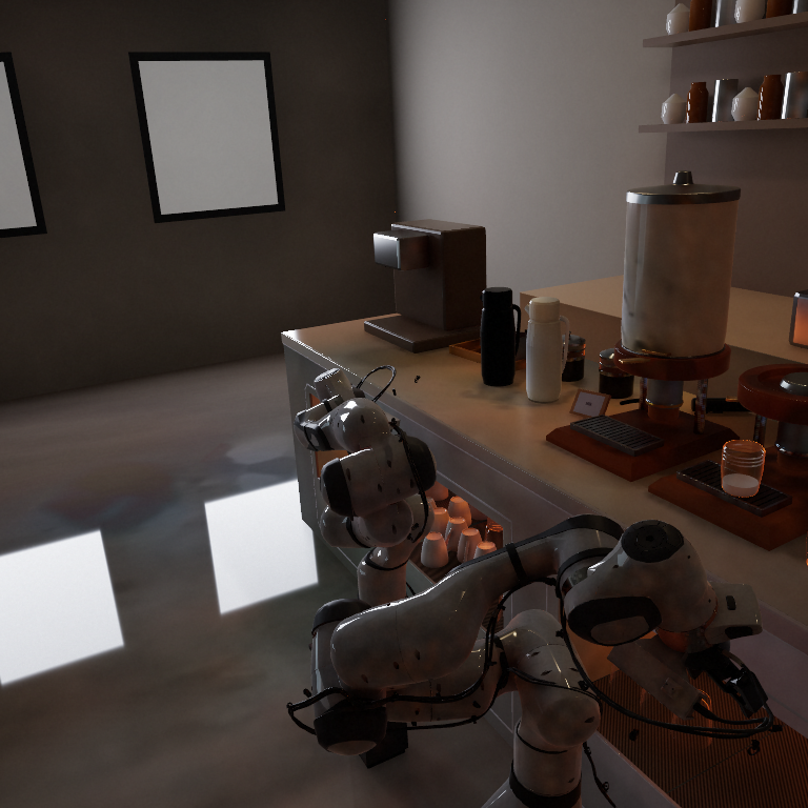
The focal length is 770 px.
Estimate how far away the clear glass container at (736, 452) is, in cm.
135.1
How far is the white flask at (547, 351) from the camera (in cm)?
200.0
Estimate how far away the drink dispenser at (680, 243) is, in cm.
155.2
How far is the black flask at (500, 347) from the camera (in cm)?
212.4
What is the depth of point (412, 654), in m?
0.982
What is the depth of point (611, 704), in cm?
85.4
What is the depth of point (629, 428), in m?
1.668
